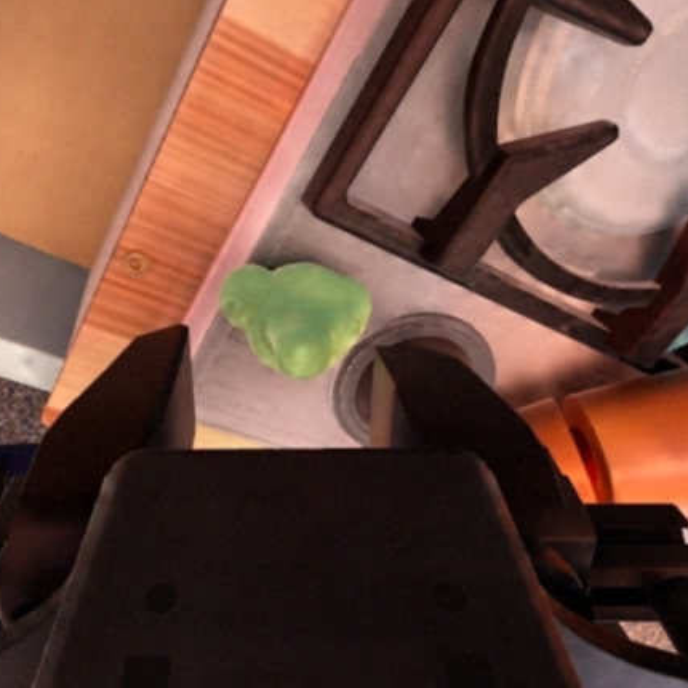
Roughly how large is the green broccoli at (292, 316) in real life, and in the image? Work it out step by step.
Physical size ≈ 3.3 cm
Opposite edges: (219, 290), (356, 339)
Apparent size = sqrt((356 - 219)^2 + (339 - 290)^2) = 145 px
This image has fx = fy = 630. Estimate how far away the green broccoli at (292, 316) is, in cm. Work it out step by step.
Distance = focal length * physical size / apparent size = 630 * 3.3 / 145 = 14.3 cm
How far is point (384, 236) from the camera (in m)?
0.150
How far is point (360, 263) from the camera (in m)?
0.164
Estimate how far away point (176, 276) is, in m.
0.171
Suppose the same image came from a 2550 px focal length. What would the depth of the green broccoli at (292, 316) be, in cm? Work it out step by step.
Distance = focal length * physical size / apparent size = 2550 * 3.3 / 145 = 58.0 cm
